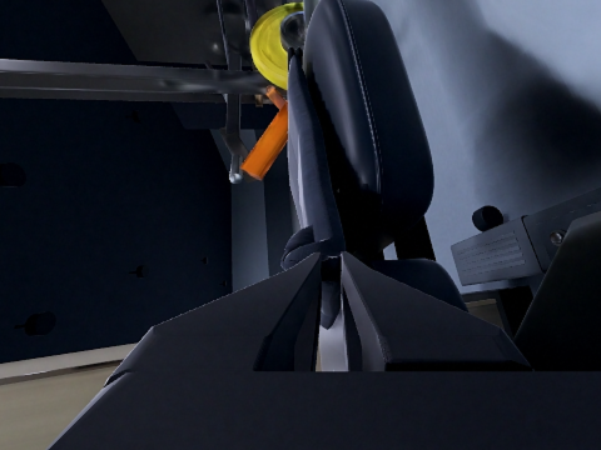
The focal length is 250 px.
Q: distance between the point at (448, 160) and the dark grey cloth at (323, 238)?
Around 71.4 centimeters

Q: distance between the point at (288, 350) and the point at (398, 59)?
Around 19.0 centimeters

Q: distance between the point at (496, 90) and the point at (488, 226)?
Around 30.0 centimeters

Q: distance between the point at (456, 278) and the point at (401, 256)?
Around 62.4 centimeters

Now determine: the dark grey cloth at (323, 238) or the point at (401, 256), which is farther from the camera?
The point at (401, 256)

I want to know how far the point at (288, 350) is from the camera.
Around 4.6 centimeters

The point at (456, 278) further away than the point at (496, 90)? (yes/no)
Yes

